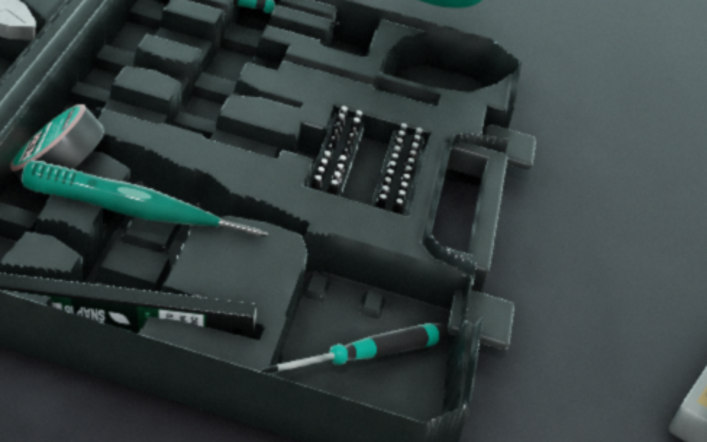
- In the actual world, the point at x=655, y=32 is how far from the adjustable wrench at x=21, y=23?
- It's about 49.3 cm.
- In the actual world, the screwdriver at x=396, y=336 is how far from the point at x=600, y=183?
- It's about 23.9 cm.
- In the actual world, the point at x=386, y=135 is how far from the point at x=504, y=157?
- It's about 7.1 cm.
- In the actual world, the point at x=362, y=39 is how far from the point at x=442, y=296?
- It's about 25.6 cm.
